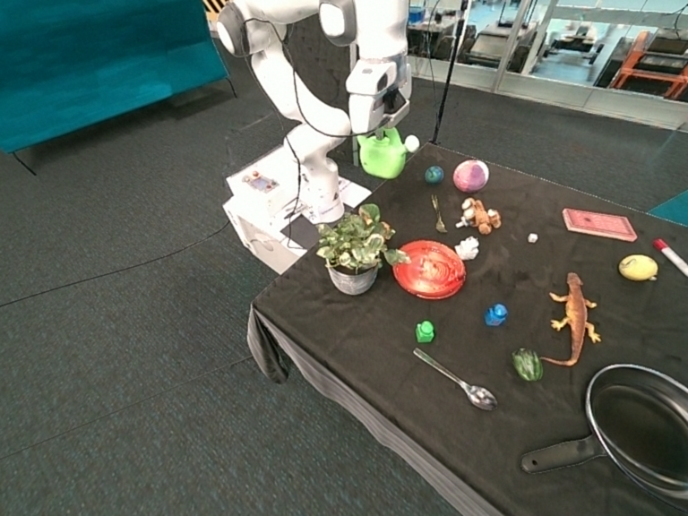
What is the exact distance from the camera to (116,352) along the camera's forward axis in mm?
1261

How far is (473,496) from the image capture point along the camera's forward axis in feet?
1.688

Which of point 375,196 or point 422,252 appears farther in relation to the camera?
point 375,196

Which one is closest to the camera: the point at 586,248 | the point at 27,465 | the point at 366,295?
the point at 366,295

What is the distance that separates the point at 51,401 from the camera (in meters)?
1.145

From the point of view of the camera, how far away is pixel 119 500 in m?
0.933

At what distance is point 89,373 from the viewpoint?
1210 millimetres

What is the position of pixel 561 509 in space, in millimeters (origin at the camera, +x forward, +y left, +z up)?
(458, -374, -432)

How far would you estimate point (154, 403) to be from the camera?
1.116 meters

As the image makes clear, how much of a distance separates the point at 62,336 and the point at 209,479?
42.36 inches

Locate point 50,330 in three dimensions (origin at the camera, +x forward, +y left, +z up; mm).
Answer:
(1354, 1493, -367)

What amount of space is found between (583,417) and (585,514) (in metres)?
0.160

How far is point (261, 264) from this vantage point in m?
1.527

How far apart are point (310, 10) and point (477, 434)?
0.982m

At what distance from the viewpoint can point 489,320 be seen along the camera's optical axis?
0.647 m

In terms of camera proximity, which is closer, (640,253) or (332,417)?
(640,253)

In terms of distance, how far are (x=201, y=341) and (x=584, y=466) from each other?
136.7 cm
